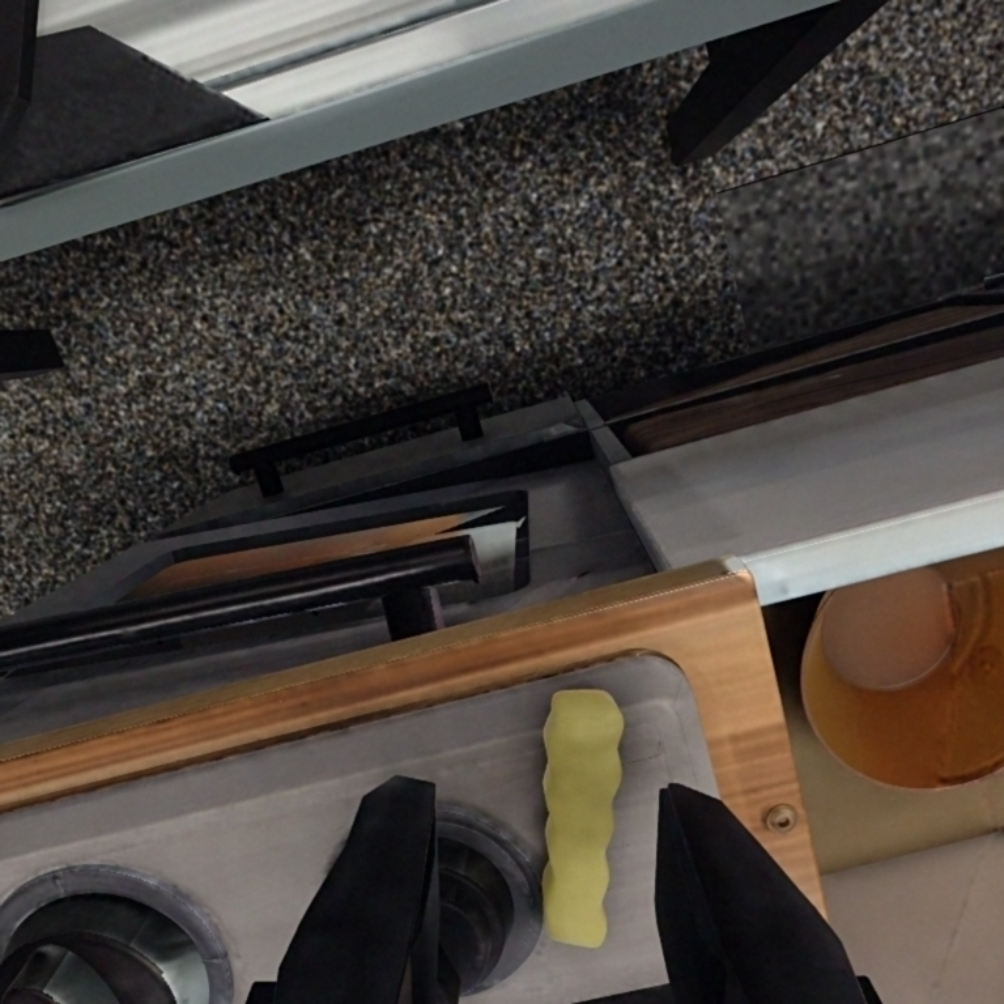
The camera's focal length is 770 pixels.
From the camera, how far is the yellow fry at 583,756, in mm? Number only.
150
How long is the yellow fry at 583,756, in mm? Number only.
53
